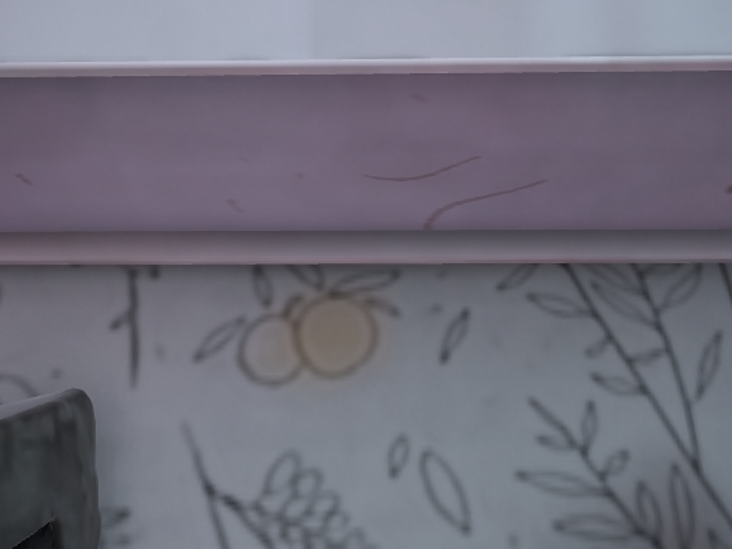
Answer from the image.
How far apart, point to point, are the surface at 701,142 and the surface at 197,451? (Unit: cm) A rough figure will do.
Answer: approximately 6 cm
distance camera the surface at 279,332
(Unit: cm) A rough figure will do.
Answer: approximately 11 cm
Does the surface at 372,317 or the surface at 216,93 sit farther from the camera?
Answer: the surface at 372,317
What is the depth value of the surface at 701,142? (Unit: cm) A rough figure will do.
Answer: approximately 9 cm
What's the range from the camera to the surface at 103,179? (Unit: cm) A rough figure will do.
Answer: approximately 10 cm
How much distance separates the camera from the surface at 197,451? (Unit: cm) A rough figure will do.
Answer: approximately 10 cm
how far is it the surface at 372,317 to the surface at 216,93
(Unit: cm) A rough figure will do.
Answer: approximately 3 cm
